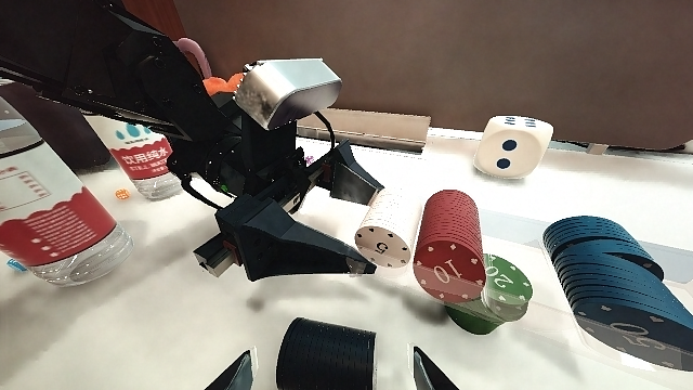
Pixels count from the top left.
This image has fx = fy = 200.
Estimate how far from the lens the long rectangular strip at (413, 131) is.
approximately 478 mm
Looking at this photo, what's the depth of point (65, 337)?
approximately 159 mm
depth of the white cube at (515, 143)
approximately 302 mm
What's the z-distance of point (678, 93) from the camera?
approximately 324 mm
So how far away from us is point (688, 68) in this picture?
approximately 309 mm
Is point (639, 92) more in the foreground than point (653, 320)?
no
